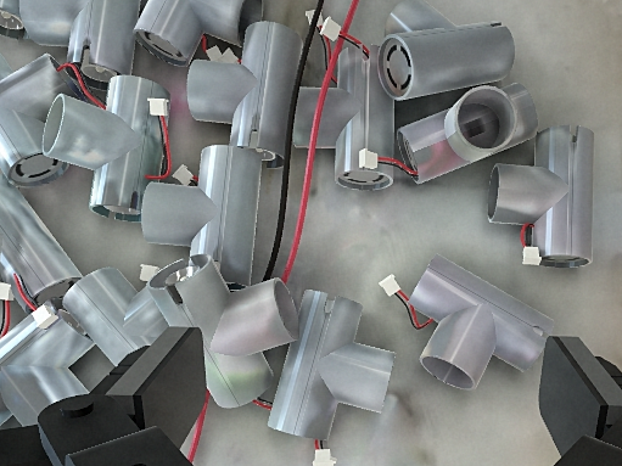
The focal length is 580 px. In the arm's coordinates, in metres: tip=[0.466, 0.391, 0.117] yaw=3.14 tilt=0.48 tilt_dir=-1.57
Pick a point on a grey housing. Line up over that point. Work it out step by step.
Grey housing: at (173, 17)
Going straight down, the gripper lands at: (375, 369)
Error right in the picture ≈ -0.115 m
Error up in the picture ≈ 0.191 m
Picture right, in the arm's axes = (cos(yaw), sin(yaw)) = (cos(3.14), sin(3.14)) = (-1.000, 0.002)
Picture up, in the arm's axes = (-sin(yaw), cos(yaw)) = (-0.002, -1.000)
Move = error right * picture right + error up * picture up = -0.115 * (-1.000, 0.002) + 0.191 * (-0.002, -1.000) = (0.115, -0.191) m
Target = tip + move = (0.466, 0.391) + (0.115, -0.191) = (0.581, 0.200) m
Distance to move = sqrt(0.115^2 + (-0.191)^2) = 0.223 m
Lined up already (within 0.02 m)? 0.223 >= 0.02, so no
